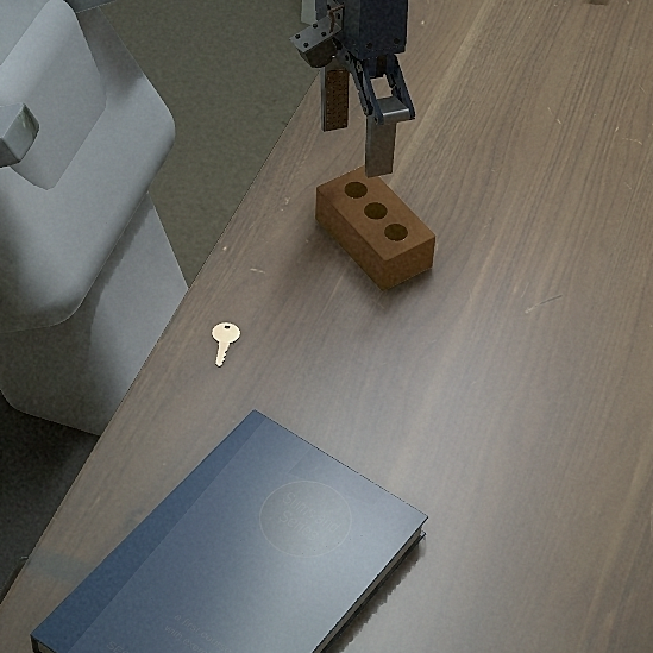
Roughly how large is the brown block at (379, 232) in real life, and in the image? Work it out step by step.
True span ~ 10.8 cm
Edges: (331, 179), (417, 273)
Apparent span = sqrt((417 - 331)**2 + (273 - 179)**2) = 127 px
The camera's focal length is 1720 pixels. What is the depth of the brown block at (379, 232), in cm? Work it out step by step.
Distance = focal length * true span / apparent span = 1720 * 10.8 / 127 = 146.3 cm
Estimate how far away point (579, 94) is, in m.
1.610
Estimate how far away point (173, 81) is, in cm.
284.2
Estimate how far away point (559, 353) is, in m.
1.403
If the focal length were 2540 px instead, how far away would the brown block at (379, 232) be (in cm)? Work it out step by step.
Distance = focal length * true span / apparent span = 2540 * 10.8 / 127 = 216.0 cm
